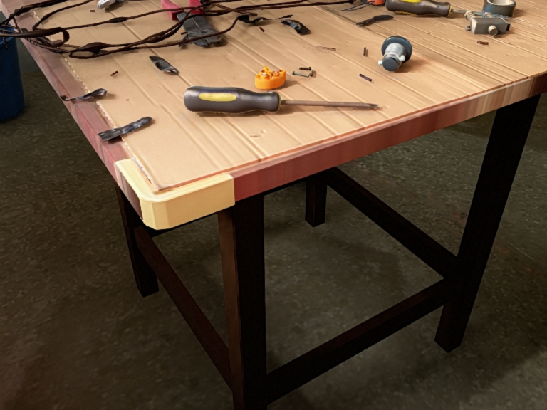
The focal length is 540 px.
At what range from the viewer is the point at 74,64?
0.616 metres

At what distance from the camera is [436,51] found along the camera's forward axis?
0.644 metres

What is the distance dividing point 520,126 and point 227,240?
49.0 cm

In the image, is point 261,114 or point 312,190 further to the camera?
point 312,190

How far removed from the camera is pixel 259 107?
1.663ft

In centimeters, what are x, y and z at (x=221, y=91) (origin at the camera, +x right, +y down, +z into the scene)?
(-4.8, -10.5, 49.9)

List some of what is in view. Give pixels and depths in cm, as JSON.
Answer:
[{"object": "long dark wire", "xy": [97, 44], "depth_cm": 63.2}, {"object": "metal connector", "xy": [490, 28], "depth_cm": 67.5}, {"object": "brown wire", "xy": [45, 32], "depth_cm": 56.7}, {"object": "black tape scrap", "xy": [127, 128], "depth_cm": 48.9}]

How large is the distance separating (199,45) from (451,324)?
0.758m

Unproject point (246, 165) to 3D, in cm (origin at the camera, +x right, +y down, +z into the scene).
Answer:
(-2.3, -3.3, 44.9)

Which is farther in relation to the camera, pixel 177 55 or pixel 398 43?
pixel 177 55

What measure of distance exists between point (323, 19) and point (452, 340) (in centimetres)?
70.9

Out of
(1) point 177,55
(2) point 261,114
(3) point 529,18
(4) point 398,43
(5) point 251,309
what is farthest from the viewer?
(3) point 529,18

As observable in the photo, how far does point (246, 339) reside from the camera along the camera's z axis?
0.707 metres

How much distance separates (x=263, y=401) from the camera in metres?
0.813

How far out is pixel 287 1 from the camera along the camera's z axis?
804 mm

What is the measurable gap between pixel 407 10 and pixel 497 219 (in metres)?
0.403

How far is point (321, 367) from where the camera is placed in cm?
87.9

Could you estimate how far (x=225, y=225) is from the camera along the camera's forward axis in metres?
0.605
